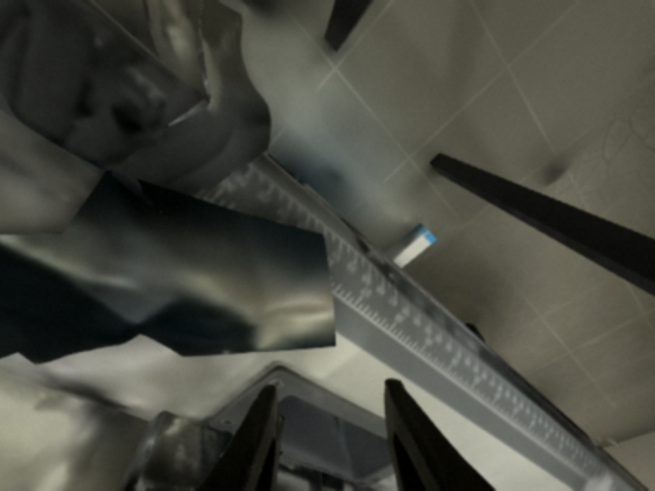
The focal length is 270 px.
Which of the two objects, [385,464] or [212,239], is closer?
[212,239]

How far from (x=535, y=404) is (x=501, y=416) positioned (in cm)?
4.4

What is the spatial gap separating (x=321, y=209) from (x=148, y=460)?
144 millimetres

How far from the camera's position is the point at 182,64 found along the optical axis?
0.499ft

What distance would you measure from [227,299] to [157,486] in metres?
0.101

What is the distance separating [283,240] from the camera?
3.79 inches

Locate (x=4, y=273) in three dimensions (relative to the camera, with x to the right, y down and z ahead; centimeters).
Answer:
(-11.7, 1.0, 9.4)

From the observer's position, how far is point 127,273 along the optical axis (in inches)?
3.80

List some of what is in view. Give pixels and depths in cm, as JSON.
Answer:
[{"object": "grey fabric strips", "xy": [214, 36], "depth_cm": 15.6}, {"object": "black cloth scrap", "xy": [255, 303], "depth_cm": 10.4}]

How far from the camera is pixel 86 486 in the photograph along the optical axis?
0.114 m

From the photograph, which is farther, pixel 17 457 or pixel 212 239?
pixel 17 457

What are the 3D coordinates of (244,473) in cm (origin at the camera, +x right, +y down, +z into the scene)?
(-1.8, 4.8, 5.6)

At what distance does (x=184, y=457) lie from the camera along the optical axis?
0.447 ft

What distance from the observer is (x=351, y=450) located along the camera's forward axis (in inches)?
8.11

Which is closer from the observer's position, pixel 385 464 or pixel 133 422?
pixel 133 422

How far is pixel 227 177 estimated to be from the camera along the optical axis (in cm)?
9.8

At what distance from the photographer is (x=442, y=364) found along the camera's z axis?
15.3cm

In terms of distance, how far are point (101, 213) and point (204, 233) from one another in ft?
0.110
